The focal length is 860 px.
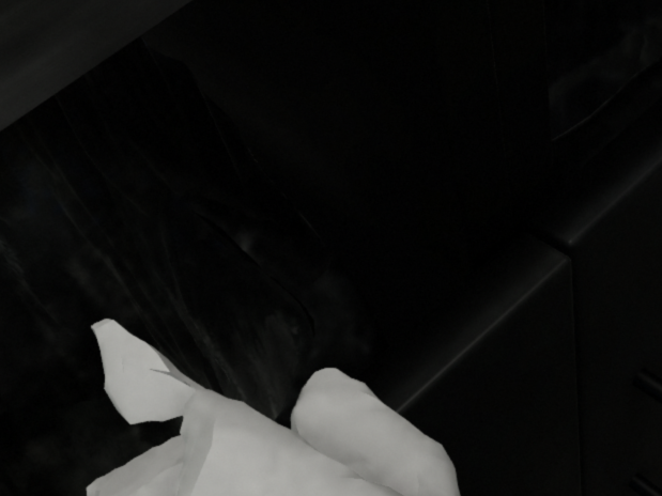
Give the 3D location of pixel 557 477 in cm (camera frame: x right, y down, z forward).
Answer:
(9.2, 9.3, 34.8)

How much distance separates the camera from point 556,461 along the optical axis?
338 millimetres

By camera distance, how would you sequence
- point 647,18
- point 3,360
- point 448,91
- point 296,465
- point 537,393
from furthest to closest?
point 647,18 → point 3,360 → point 537,393 → point 448,91 → point 296,465

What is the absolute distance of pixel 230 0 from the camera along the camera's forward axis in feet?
0.961

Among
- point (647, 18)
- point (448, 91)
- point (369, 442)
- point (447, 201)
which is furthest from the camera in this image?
point (647, 18)

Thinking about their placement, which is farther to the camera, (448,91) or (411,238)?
(411,238)

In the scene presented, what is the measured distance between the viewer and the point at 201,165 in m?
0.327

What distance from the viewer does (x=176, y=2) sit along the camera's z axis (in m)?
0.124

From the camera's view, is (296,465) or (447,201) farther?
(447,201)

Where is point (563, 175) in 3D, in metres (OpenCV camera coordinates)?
(0.097, -0.030, 0.367)

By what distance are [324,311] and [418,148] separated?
0.078 m

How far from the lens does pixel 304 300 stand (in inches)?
12.30

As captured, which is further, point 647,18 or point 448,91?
point 647,18

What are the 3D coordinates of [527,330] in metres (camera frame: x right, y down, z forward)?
(0.061, 0.026, 0.267)

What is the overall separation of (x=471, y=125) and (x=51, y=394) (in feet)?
1.457

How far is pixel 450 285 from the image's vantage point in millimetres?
300

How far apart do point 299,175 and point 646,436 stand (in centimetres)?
21.2

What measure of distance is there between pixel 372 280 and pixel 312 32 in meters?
0.126

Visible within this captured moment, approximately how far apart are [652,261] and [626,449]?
0.416 ft

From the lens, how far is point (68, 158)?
16.35 inches

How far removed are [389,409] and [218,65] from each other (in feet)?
0.798

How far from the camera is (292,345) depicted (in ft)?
1.159

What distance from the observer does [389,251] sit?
1.061ft
